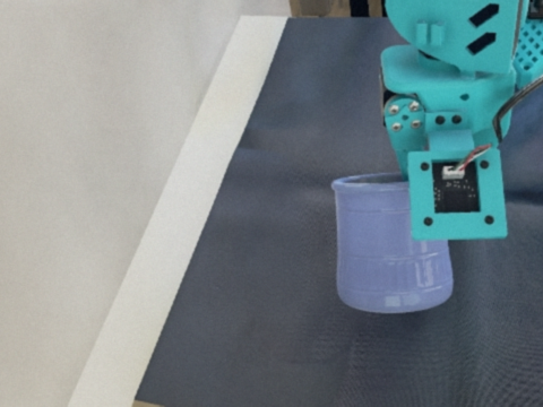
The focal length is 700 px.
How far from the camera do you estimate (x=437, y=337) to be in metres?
0.435

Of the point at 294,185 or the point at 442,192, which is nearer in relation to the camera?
the point at 442,192

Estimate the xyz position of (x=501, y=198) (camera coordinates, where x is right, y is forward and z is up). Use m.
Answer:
(0.106, 0.324, 0.002)

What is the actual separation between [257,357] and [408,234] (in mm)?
133

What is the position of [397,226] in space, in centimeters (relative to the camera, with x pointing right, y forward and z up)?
(6.9, 38.6, -1.3)

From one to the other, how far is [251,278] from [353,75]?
8.86 inches

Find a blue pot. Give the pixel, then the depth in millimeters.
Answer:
(382, 218), 387 millimeters

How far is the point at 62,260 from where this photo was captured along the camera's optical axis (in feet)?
1.437

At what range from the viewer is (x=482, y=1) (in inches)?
12.54

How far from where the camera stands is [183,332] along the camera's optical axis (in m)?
0.472

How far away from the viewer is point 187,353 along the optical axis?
46.1 cm

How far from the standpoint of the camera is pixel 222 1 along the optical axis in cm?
66.3

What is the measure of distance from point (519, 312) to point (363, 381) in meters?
0.107

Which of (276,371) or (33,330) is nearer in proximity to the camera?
(33,330)

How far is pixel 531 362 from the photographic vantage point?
41.3cm

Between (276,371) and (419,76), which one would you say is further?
(276,371)

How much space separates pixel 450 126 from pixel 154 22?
0.900 feet

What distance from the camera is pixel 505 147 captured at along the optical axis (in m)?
0.529
